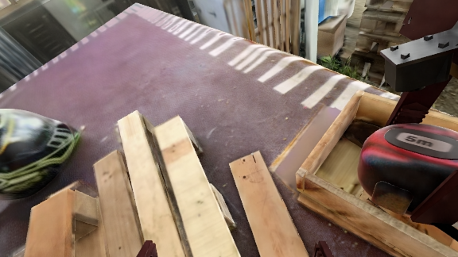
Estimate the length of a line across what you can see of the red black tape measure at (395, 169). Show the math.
Real span ≈ 7.3 cm
Endpoints: (369, 195), (441, 126)
Apparent span = √((441 - 369)² + (195 - 126)²) = 100 px
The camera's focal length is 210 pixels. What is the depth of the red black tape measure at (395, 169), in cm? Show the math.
Distance from the camera = focal length · real span / apparent span = 210 · 7.3 / 100 = 15.3 cm
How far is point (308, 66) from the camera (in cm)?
67.8
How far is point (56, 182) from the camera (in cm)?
71.6
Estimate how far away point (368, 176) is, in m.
0.164
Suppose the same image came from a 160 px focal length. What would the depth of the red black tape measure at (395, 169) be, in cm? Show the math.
Distance from the camera = focal length · real span / apparent span = 160 · 7.3 / 100 = 11.7 cm
